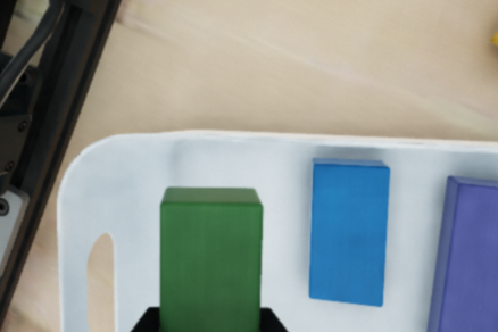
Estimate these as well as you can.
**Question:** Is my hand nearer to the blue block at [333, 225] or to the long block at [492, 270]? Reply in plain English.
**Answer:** Out of the blue block at [333, 225] and the long block at [492, 270], the TCP is closer to the blue block.

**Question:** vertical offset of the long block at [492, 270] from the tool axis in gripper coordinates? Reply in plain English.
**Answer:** The up/down move of the end effector in its own frame that lines it up with the long block at [492, 270] is 0.014 m down.

